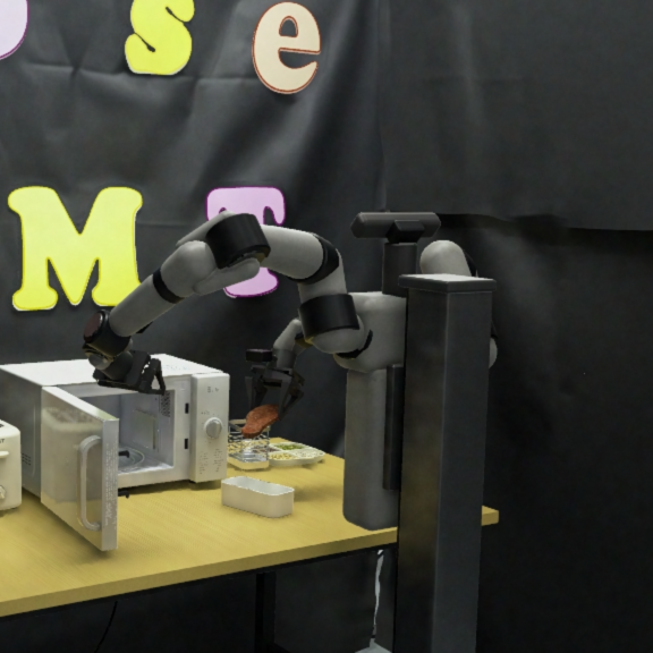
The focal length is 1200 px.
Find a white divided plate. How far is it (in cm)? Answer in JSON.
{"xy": [306, 460], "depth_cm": 285.1}
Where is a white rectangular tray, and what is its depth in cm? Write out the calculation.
Position in the image: (232, 488)
Opposite edges: (221, 488), (293, 506)
Size in pixels = sqrt((293 - 221)^2 + (506 - 488)^2) = 74 px
True size ≈ 15.9 cm
Depth = focal length * true size / size in pixels = 1200 * 15.9 / 74 = 257.8 cm
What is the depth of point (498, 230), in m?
3.03
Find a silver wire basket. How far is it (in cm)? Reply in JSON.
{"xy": [244, 463], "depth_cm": 276.8}
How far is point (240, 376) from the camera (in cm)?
323.2
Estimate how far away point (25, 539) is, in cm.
222.9
